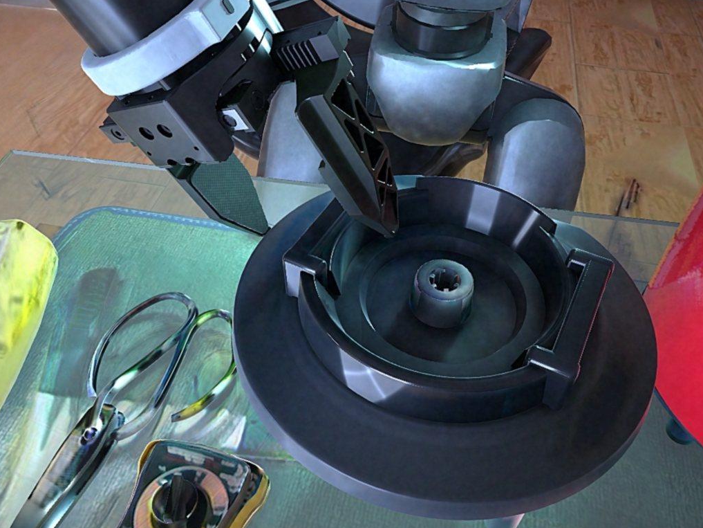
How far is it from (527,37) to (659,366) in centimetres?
97.6

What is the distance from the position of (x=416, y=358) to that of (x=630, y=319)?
9.5 centimetres

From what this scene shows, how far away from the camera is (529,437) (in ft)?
0.74

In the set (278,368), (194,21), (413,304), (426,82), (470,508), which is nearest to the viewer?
(194,21)

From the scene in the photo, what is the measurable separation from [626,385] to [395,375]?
0.10 meters

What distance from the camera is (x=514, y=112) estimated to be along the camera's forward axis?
616 mm

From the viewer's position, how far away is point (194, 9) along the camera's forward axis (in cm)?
18.2

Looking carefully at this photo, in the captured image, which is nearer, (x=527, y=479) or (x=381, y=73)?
(x=527, y=479)

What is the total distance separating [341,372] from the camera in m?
0.23

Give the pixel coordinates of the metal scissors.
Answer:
[55,503]

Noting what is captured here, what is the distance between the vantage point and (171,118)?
198mm

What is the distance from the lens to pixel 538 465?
21.8 centimetres

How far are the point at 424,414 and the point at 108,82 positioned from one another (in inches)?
6.11

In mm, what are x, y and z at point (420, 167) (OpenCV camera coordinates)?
(116, -162, 1039)

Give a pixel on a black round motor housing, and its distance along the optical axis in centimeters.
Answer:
(502, 335), 26.1 centimeters

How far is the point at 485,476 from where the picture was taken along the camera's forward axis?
0.21m

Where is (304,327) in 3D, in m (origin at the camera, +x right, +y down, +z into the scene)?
(-0.019, 0.026, 0.251)

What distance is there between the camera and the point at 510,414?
0.23 metres

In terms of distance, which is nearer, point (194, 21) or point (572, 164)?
point (194, 21)
